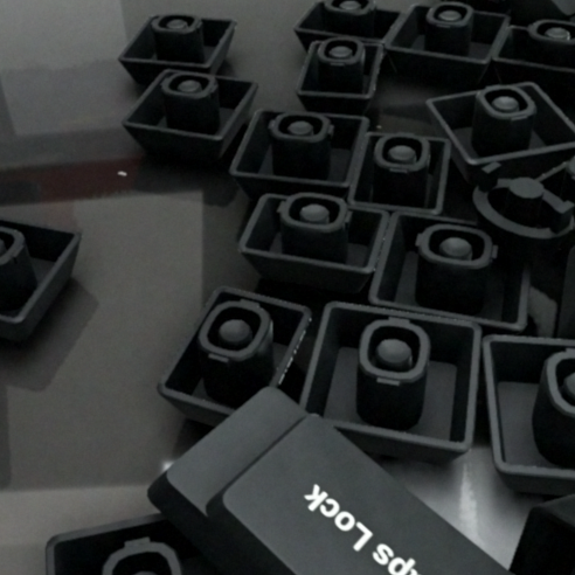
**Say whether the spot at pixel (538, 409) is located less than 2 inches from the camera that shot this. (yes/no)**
no

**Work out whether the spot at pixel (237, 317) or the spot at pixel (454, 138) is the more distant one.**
the spot at pixel (454, 138)

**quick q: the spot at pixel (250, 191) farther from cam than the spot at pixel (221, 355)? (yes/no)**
yes

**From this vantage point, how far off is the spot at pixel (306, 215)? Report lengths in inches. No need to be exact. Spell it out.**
four inches

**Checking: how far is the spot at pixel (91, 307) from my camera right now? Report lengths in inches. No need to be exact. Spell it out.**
four inches

